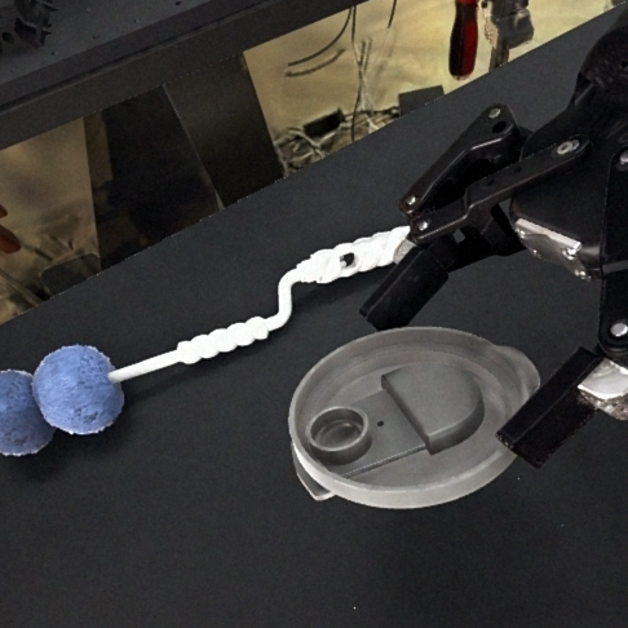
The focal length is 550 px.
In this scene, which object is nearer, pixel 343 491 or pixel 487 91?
pixel 343 491

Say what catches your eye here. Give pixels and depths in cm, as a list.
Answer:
- flask lid (424,420): 19.0 cm
- stick (29,402): 34.3 cm

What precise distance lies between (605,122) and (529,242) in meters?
0.05

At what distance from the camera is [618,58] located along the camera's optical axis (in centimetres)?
18.5

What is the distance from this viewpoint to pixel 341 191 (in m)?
0.44

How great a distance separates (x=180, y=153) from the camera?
102.0 centimetres

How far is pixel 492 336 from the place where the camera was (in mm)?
363

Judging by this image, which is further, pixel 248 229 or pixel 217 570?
pixel 248 229

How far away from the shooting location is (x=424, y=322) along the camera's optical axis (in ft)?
1.24

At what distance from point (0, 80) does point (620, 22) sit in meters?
0.38

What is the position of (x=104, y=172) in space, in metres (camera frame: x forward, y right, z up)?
(1.026, -0.377, 0.248)

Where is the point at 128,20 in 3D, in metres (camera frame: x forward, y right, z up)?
(0.402, -0.126, 0.197)

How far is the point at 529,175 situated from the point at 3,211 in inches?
20.67

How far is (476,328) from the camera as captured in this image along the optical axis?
368 mm

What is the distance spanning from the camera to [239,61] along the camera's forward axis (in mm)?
516

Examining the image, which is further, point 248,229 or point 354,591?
point 248,229

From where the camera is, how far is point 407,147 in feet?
1.46

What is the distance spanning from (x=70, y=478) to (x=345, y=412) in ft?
0.83
